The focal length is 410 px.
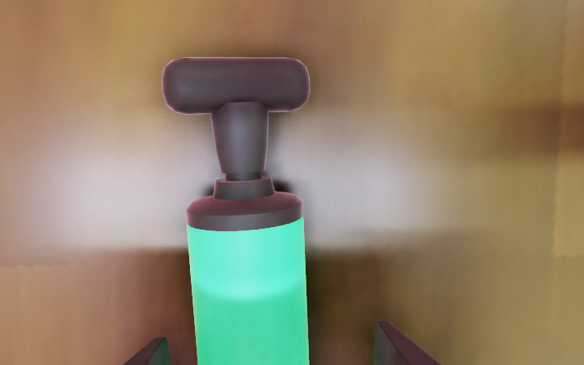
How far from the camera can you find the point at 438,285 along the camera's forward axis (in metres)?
0.13

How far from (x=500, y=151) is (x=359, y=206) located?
45 mm

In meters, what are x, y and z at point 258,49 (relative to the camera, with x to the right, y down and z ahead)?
(-0.009, -0.038, 0.116)

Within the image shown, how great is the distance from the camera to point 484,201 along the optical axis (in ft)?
0.41

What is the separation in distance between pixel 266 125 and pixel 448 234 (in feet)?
0.21

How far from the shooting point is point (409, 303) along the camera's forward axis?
126 millimetres

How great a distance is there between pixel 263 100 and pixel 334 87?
2.9cm

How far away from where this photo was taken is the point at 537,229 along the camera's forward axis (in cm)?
12.5

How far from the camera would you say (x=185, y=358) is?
12.6 centimetres

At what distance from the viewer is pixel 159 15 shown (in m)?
0.11

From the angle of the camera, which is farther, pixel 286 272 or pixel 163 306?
pixel 163 306

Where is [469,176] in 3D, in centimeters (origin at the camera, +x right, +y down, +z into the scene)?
(5.3, -0.2, 12.3)

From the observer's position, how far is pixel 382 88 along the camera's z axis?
119 millimetres

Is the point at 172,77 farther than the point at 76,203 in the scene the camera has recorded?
No

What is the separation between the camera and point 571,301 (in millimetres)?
128

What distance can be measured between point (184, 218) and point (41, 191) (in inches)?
1.62

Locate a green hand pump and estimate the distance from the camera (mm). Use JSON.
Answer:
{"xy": [272, 325], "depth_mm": 95}
